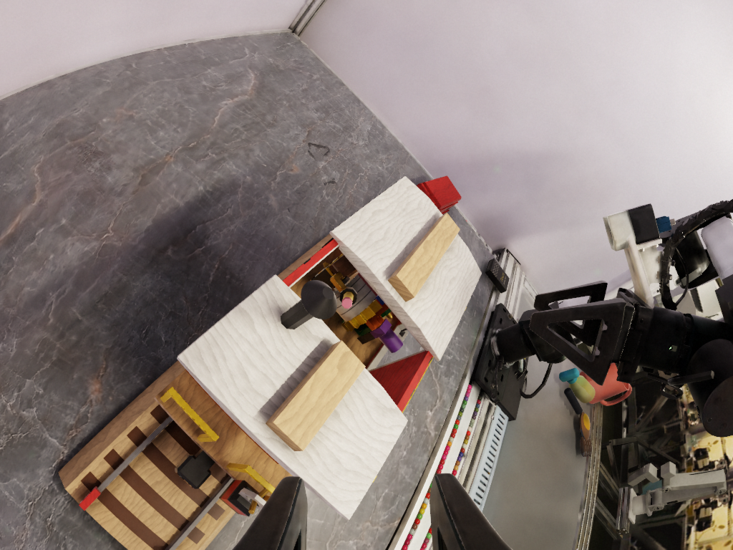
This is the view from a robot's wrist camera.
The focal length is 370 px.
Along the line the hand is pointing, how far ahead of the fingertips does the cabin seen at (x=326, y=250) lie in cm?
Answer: 16.7
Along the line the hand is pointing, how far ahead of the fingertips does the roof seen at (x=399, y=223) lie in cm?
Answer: 22.0
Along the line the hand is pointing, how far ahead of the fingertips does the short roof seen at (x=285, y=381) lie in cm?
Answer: 8.2
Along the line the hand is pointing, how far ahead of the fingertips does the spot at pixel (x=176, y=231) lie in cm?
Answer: 28.9
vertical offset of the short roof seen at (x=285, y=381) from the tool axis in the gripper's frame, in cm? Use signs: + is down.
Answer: 2.3
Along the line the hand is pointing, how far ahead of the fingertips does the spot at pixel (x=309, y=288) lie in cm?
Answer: 9.1
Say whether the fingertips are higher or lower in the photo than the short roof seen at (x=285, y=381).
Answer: lower
